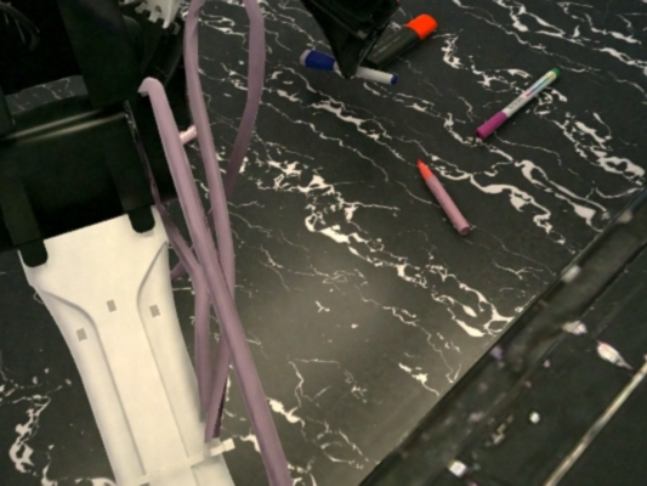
the magenta pen cap at (491, 126) camera range: 79.7 cm.
depth of point (177, 242): 39.3 cm.
camera-to-pink pen at (459, 221) distance: 71.4 cm.
